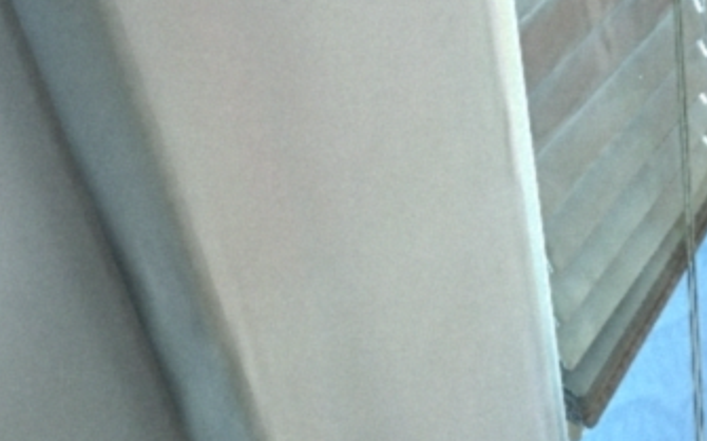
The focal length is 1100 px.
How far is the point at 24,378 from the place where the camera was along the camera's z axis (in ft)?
0.620

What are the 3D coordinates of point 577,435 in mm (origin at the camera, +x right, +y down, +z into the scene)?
(70, 67, 339)

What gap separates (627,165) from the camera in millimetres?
339

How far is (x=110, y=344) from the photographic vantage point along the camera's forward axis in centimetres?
20.2

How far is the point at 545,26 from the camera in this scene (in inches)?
11.32

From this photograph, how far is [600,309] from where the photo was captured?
0.343 m

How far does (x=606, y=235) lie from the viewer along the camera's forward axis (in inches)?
13.34

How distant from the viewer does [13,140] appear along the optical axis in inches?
7.01

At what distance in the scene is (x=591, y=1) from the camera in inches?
11.98

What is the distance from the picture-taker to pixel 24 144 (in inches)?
7.08

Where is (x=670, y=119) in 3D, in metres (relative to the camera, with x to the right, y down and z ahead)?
(0.106, -0.034, 0.359)
